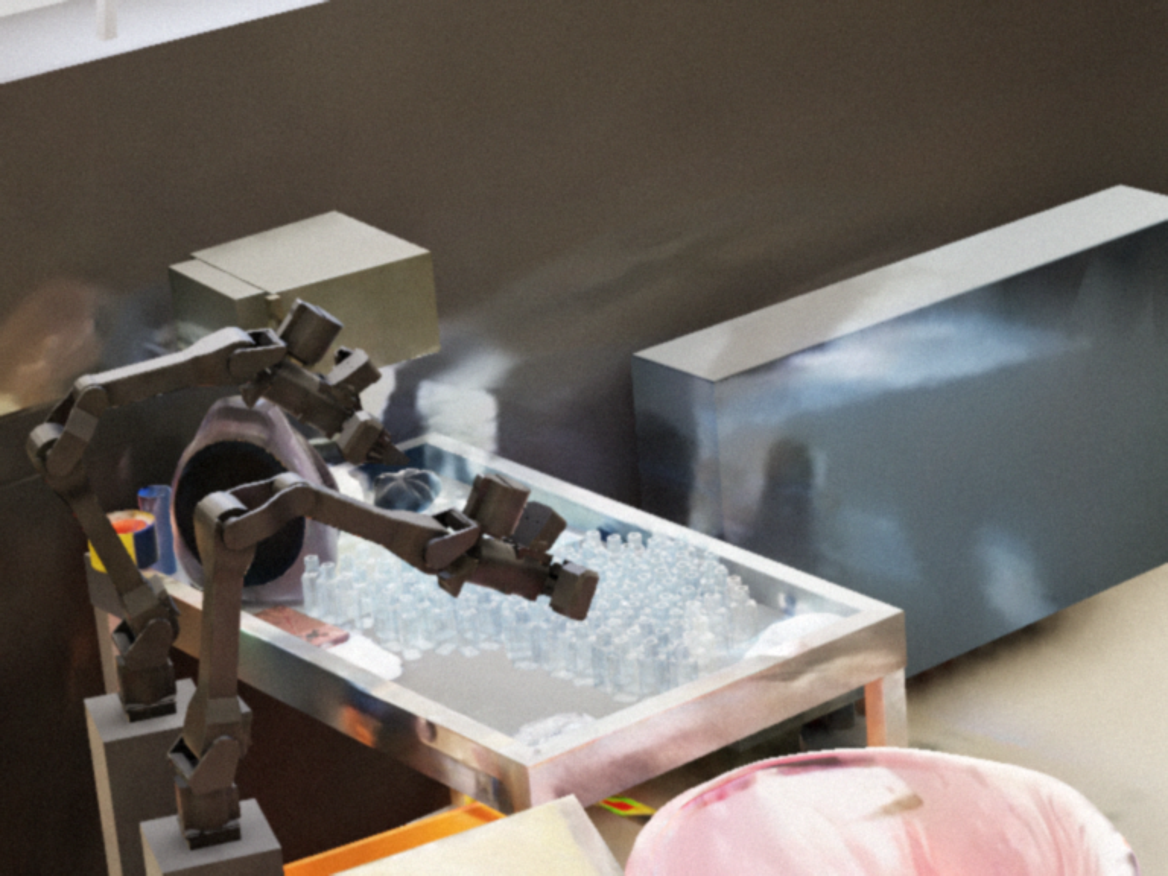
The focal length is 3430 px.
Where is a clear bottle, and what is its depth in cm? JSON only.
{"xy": [522, 631], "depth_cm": 433.9}
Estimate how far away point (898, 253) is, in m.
5.604
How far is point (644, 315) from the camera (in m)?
5.285
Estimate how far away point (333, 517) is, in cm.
392.6
